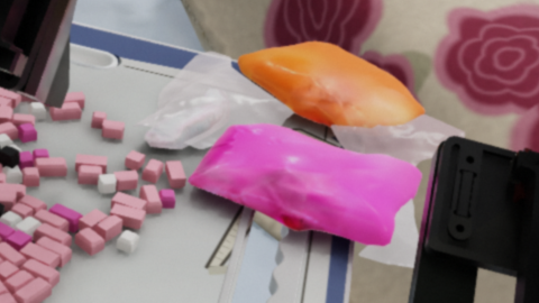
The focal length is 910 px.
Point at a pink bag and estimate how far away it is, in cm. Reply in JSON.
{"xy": [299, 192], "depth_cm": 48.3}
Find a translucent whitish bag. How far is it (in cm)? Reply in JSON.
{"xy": [216, 107], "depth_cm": 54.8}
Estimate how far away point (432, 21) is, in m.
0.91
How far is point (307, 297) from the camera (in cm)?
45.4
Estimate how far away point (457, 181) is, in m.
0.34
